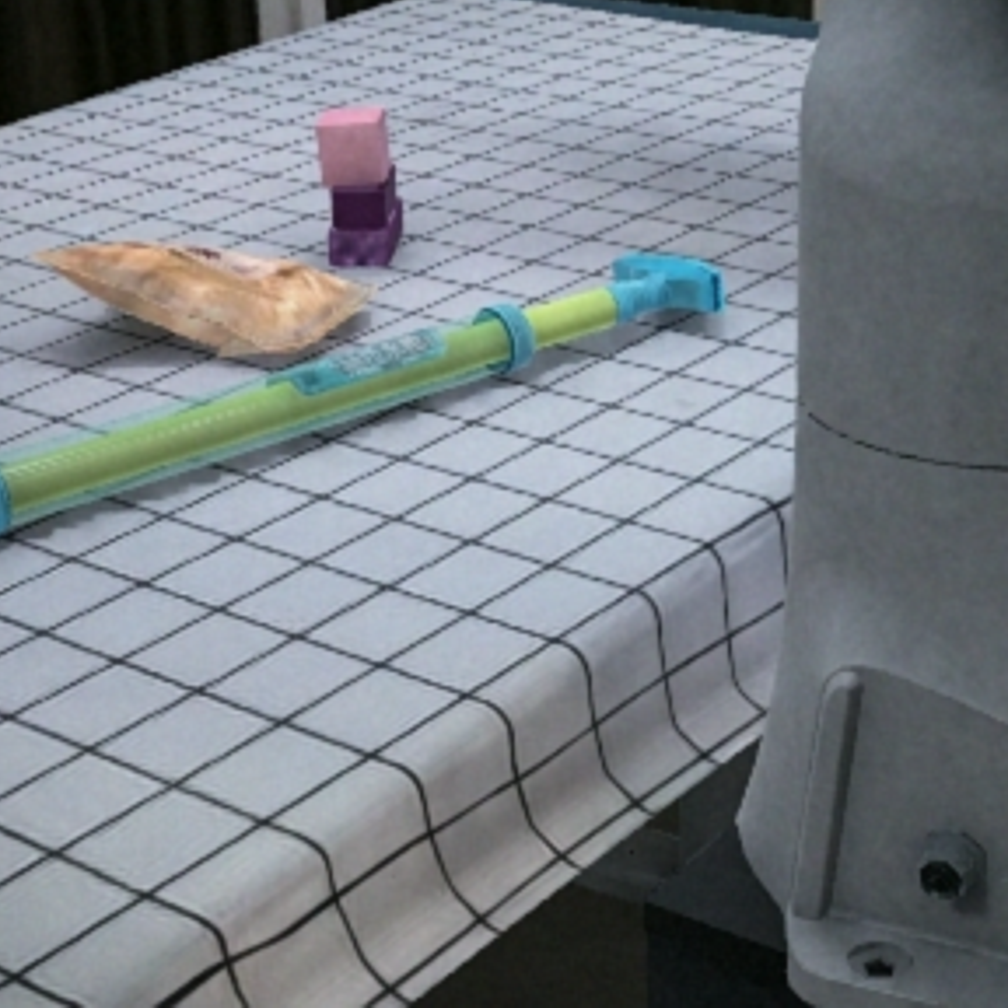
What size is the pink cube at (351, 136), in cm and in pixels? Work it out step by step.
Physical size ≈ 3.9 cm
Endpoints: (350, 108), (355, 184)
Apparent size = √((355 − 350)² + (184 − 108)²) = 76 px
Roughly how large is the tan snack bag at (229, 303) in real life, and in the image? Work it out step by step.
Physical size ≈ 12.8 cm
Endpoints: (59, 275), (339, 322)
Apparent size = √((339 − 59)² + (322 − 275)²) = 284 px
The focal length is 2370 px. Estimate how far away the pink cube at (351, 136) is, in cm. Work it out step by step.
Distance from the camera = focal length × physical size ÷ apparent size = 2370 × 3.9 ÷ 76 = 121.6 cm
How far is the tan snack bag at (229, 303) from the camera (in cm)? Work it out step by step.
Distance from the camera = focal length × physical size ÷ apparent size = 2370 × 12.8 ÷ 284 = 106.8 cm
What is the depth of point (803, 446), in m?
0.626
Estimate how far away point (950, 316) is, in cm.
57.1
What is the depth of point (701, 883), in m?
0.657
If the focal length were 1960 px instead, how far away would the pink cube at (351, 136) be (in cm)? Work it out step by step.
Distance from the camera = focal length × physical size ÷ apparent size = 1960 × 3.9 ÷ 76 = 100.6 cm
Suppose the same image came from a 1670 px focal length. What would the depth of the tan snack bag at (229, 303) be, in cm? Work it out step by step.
Distance from the camera = focal length × physical size ÷ apparent size = 1670 × 12.8 ÷ 284 = 75.3 cm
